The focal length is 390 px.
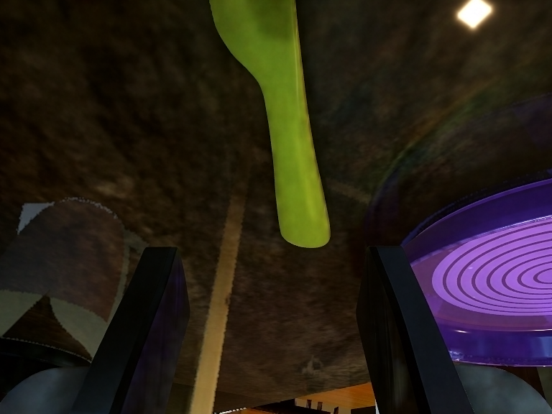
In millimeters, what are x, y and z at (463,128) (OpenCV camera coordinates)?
(62, -26, 129)

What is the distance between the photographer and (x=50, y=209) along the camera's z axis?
192mm

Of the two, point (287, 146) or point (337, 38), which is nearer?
point (337, 38)

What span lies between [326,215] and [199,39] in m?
0.085

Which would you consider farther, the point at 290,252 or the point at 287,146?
the point at 290,252

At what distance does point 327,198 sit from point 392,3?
0.273 feet

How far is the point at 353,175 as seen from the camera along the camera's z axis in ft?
0.502

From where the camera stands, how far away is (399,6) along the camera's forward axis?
9.8cm

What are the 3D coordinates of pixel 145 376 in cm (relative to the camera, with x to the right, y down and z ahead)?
(-2.0, 2.6, 6.1)

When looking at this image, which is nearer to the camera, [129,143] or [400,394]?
[400,394]

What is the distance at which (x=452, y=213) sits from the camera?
165 mm

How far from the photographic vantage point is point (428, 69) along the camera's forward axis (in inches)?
4.42

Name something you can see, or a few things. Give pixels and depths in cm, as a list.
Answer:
- yellow-green utensil (303, 204): 15.5 cm

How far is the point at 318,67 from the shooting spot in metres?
0.115

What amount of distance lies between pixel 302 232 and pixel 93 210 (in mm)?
103

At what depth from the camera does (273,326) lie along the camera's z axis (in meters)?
0.310

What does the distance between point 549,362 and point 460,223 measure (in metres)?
0.174

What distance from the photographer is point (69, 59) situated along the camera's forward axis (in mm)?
120
